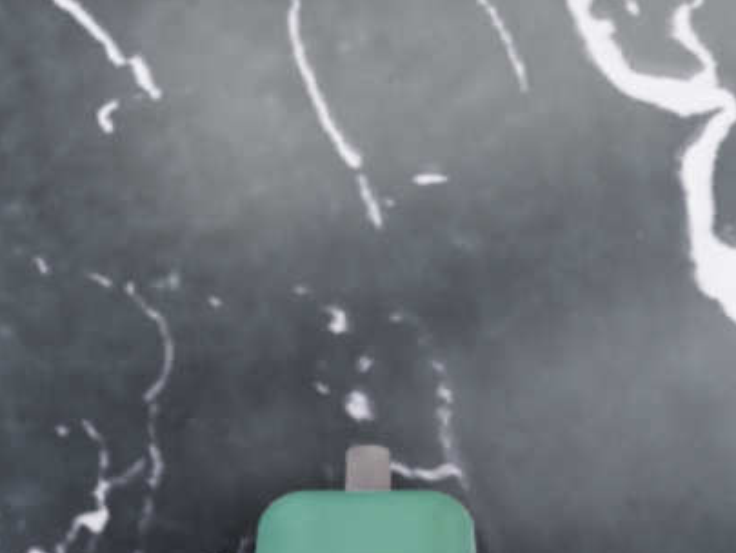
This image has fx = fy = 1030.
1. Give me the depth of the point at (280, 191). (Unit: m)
0.157 metres.
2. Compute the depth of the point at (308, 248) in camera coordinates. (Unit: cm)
15.8 centimetres.
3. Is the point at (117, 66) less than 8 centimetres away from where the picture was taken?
No.
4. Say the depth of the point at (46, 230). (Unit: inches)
6.3 inches.
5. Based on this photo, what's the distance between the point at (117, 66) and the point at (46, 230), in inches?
1.1 inches.
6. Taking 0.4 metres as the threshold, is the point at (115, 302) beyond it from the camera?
No.
